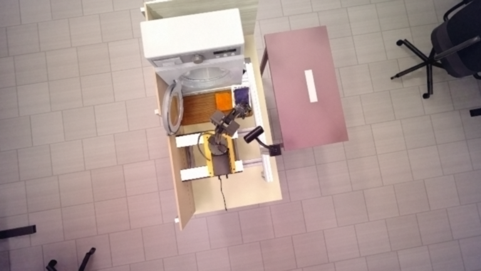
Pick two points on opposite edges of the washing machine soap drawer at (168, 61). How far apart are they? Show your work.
Real span ≈ 10.0 cm
Edge pixels: (156, 64), (181, 60)
Span in pixels = √((181 - 156)² + (64 - 60)²) = 25 px
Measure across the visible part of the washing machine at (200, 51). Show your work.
Real span ≈ 36.4 cm
Edge pixels: (147, 59), (244, 45)
Span in pixels = √((244 - 147)² + (59 - 45)²) = 98 px
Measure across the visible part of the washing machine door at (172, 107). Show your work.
Real span ≈ 23.1 cm
Edge pixels: (172, 83), (172, 134)
Span in pixels = 134 - 83 = 51 px
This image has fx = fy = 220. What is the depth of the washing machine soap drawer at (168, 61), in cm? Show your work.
Distance from the camera = focal length · real span / span in pixels = 220 · 10.0 / 25 = 88.0 cm
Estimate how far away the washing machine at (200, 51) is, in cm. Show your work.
Distance from the camera = focal length · real span / span in pixels = 220 · 36.4 / 98 = 81.7 cm
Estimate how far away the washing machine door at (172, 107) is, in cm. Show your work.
Distance from the camera = focal length · real span / span in pixels = 220 · 23.1 / 51 = 99.6 cm
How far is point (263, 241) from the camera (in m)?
2.047
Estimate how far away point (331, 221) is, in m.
2.073
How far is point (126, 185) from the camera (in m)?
2.062
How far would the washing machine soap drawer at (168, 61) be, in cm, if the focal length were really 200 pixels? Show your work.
Distance from the camera = focal length · real span / span in pixels = 200 · 10.0 / 25 = 80.0 cm
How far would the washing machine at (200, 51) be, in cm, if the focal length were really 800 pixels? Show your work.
Distance from the camera = focal length · real span / span in pixels = 800 · 36.4 / 98 = 297.1 cm
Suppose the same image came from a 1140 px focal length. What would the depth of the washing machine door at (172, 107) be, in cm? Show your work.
Distance from the camera = focal length · real span / span in pixels = 1140 · 23.1 / 51 = 516.4 cm
